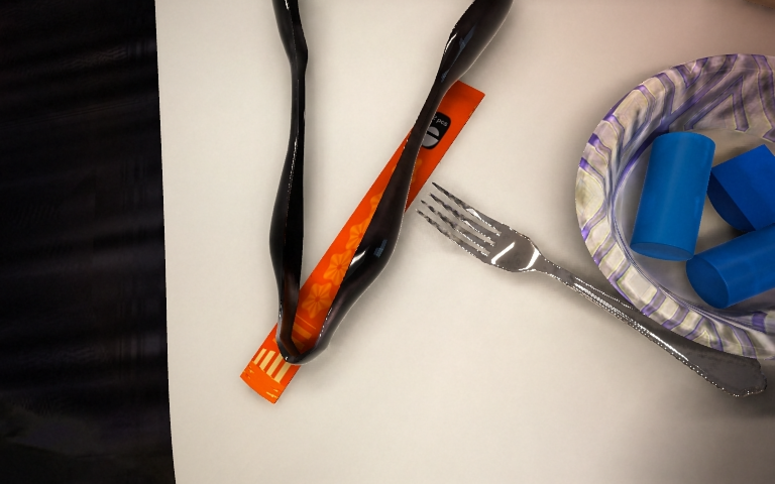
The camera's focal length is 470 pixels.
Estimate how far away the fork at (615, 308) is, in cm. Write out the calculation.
Actual size ≈ 19.3 cm
Opposite edges: (420, 201), (764, 390)
Size in the image = sqrt((764 - 420)^2 + (390 - 201)^2) = 393 px
Distance from the camera = focal length * actual size / size in the image = 470 * 19.3 / 393 = 23.1 cm
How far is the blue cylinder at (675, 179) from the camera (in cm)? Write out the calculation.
Actual size ≈ 6.4 cm
Opposite edges: (660, 259), (685, 132)
Size in the image = sqrt((685 - 660)^2 + (259 - 132)^2) = 129 px
Distance from the camera = focal length * actual size / size in the image = 470 * 6.4 / 129 = 23.3 cm
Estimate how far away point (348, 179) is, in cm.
29.2
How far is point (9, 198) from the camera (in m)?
1.24
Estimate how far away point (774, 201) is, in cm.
23.1
